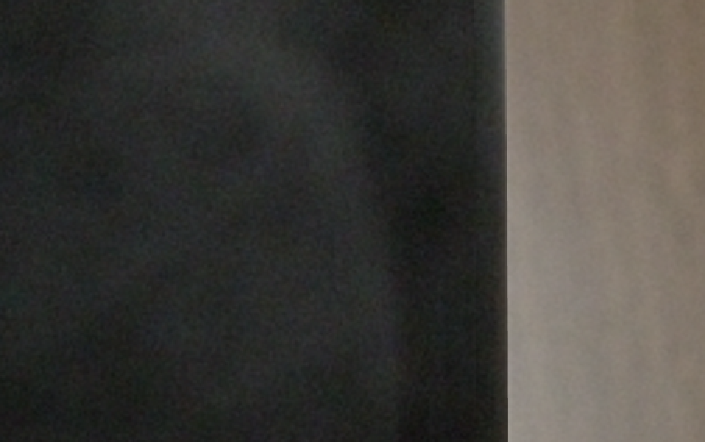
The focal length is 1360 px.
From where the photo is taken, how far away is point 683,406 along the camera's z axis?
0.298 m

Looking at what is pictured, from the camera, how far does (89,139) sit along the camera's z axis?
71mm

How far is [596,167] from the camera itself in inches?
11.55

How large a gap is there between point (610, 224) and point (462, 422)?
22.2 centimetres

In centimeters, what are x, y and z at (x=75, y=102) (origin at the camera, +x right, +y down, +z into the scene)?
(-1.5, -0.6, 7.1)

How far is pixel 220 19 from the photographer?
0.231 feet

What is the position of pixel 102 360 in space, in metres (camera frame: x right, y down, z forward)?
(-0.014, 0.007, 0.074)

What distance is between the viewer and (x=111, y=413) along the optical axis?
0.243ft

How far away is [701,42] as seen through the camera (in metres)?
0.294

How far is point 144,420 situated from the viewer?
7.4cm

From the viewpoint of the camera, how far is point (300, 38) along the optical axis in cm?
7.1

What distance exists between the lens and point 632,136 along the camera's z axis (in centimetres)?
29.4

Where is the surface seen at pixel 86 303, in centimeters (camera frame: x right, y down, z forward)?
(-1.4, 0.4, 7.3)

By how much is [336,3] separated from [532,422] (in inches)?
9.16
